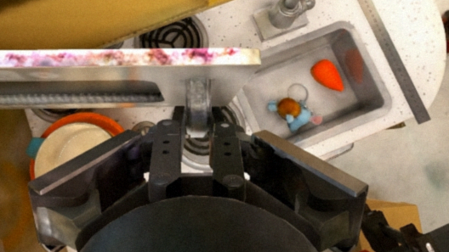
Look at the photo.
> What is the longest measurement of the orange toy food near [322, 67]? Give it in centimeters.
~7.3 cm.
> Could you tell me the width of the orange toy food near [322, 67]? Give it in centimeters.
~4.2 cm.
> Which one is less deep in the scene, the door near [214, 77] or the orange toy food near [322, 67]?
The door.
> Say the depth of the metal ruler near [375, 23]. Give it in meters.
~0.605 m.
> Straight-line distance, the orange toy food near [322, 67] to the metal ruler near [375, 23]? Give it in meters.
~0.121 m.
